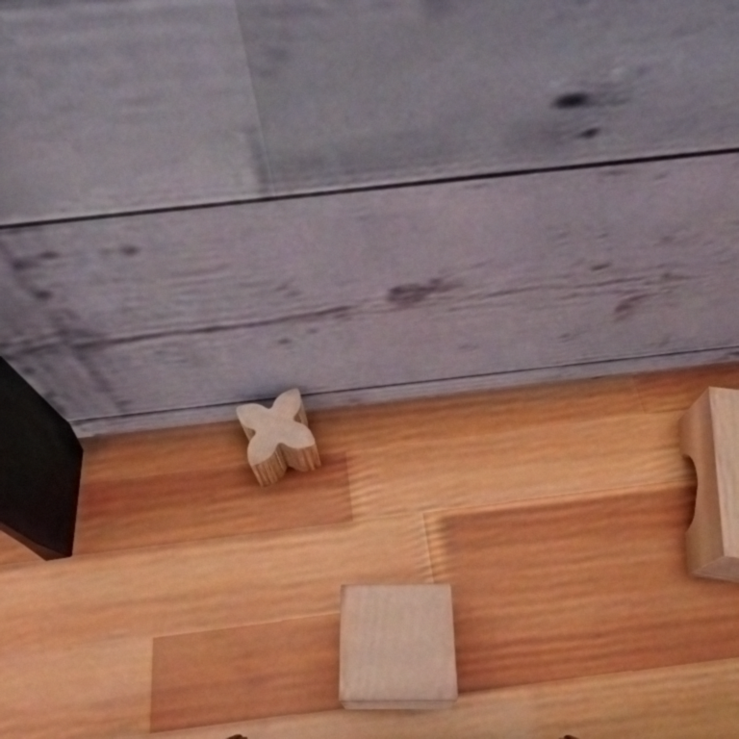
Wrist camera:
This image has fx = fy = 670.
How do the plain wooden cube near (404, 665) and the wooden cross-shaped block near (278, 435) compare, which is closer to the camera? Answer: The plain wooden cube is closest.
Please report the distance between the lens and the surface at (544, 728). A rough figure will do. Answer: It's about 21 cm away.
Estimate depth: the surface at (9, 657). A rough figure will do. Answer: It's 23 cm away.
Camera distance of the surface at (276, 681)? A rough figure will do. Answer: Close to 22 cm.
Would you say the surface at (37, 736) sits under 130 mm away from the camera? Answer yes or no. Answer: No.
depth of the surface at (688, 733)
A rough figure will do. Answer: 21 cm.
